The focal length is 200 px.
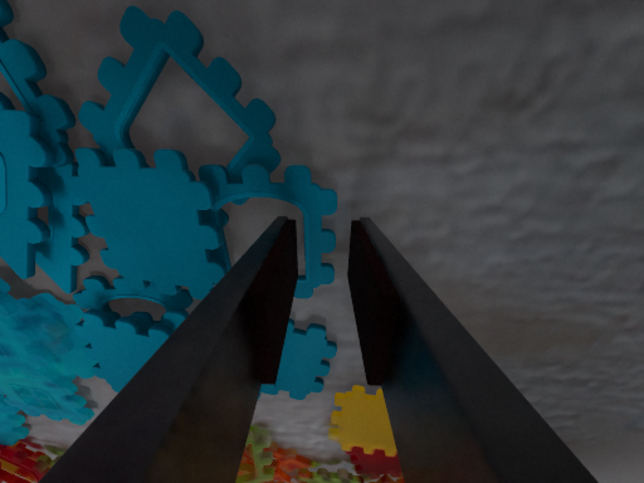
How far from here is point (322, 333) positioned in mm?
97

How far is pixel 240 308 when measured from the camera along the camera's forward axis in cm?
3.1

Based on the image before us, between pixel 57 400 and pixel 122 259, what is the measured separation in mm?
125

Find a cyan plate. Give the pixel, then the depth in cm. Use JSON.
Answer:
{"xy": [157, 245], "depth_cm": 7.6}

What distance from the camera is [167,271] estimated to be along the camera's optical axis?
0.261ft

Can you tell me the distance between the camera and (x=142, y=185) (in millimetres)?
67

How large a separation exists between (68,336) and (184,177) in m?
0.12

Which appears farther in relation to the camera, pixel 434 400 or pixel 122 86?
pixel 122 86

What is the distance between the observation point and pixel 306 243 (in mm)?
78

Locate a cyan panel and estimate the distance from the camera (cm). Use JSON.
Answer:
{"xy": [57, 345], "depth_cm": 10.3}

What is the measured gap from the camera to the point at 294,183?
6.9 centimetres

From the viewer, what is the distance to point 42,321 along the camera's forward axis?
10.0 centimetres

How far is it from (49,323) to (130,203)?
0.09 m

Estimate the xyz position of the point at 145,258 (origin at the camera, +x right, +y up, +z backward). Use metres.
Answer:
(-0.069, -0.007, -0.079)

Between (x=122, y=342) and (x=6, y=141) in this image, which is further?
(x=122, y=342)

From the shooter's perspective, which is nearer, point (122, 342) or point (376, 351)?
point (376, 351)

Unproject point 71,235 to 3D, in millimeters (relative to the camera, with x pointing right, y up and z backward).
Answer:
(-102, 2, -83)

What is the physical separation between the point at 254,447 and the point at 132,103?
182mm

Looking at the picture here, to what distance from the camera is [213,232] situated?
0.07 metres
